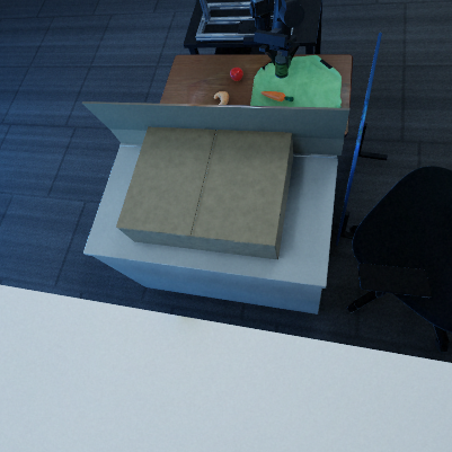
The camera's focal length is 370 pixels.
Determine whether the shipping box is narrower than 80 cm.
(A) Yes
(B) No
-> A
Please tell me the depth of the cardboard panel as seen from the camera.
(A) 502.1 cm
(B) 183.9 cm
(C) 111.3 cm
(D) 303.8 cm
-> C
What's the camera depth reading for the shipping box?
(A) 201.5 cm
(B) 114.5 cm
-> B
